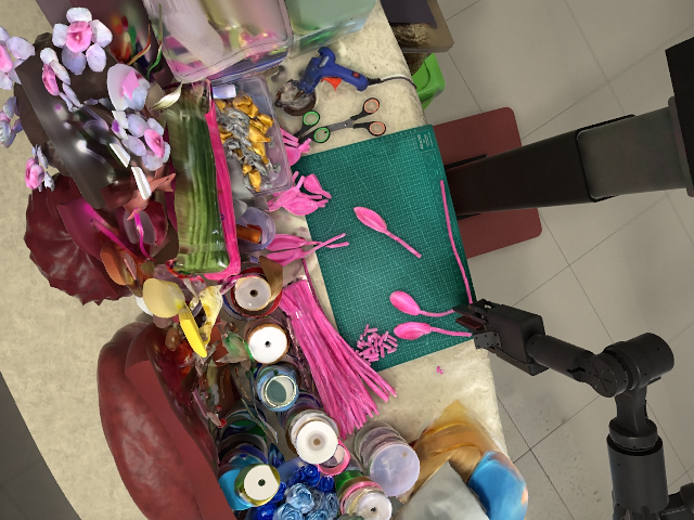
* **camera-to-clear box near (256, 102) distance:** 95.3 cm
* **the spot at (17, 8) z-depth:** 94.3 cm
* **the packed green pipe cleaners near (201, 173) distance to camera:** 82.3 cm
